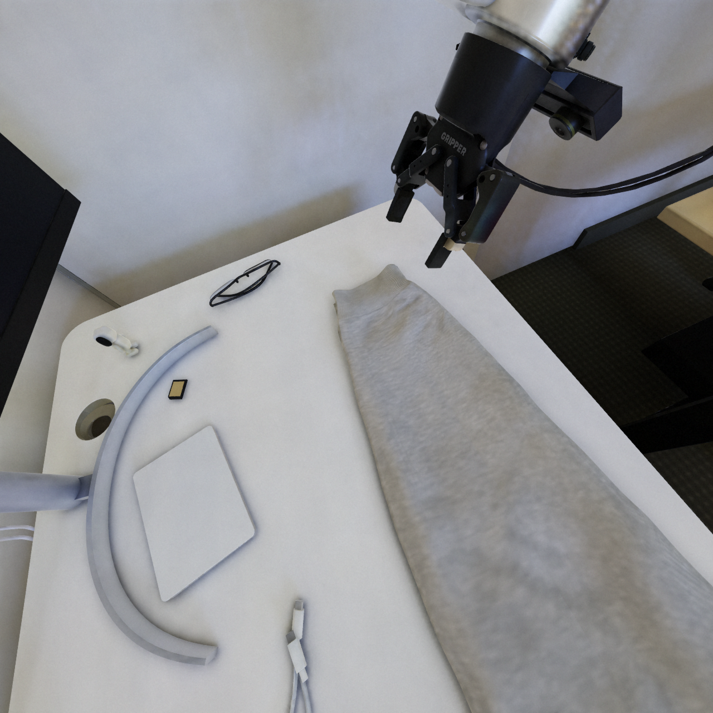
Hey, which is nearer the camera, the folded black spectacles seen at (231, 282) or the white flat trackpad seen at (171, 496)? The white flat trackpad.
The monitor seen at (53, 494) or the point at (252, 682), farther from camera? The monitor seen at (53, 494).
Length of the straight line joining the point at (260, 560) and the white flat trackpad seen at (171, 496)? 0.142 m.
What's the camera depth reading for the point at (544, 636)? 0.241 m.
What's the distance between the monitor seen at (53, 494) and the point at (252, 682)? 0.315 m.
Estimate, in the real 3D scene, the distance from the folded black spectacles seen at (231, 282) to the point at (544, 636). 0.584 m.
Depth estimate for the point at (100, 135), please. 0.475 m.
